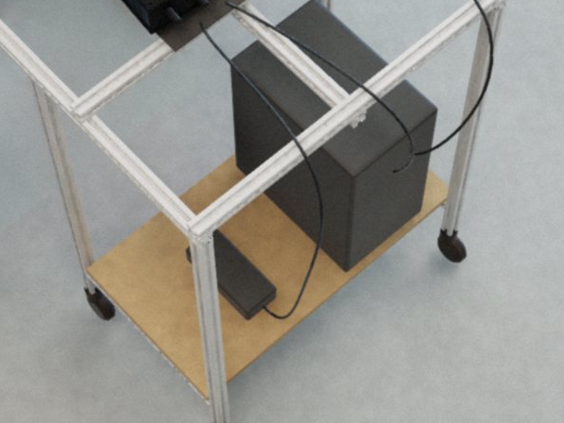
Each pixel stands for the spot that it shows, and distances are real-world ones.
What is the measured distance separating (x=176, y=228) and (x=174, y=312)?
137mm

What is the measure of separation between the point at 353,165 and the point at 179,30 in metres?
0.338

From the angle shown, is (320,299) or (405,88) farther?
(320,299)

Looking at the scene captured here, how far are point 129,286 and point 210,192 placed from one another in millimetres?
196

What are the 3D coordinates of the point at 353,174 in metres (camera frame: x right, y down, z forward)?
(0.095, -0.049, 2.080)

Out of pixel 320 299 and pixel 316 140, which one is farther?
pixel 320 299

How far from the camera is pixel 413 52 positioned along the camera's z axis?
187.6 cm

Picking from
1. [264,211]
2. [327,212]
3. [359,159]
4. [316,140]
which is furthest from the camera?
[264,211]

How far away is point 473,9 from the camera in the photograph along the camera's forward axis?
6.252 feet

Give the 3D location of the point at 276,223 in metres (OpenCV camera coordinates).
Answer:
(-0.009, 0.018, 2.384)

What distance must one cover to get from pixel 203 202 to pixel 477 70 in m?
0.526

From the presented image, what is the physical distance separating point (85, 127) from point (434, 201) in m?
0.726

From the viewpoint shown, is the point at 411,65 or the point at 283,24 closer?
the point at 411,65

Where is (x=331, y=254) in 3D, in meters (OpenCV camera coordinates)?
(0.073, 0.064, 2.337)

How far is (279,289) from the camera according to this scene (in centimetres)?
233.3

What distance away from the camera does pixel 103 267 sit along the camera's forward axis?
2.350 meters

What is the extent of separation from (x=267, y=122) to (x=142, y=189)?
16.20 inches

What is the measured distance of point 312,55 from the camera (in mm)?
2166

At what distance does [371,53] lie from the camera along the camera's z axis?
85.33 inches

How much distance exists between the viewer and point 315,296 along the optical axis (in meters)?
2.327

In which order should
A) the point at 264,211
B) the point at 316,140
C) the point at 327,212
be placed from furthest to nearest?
the point at 264,211, the point at 327,212, the point at 316,140

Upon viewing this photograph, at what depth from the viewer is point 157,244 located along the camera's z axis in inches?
93.24

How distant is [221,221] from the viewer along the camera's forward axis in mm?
1781
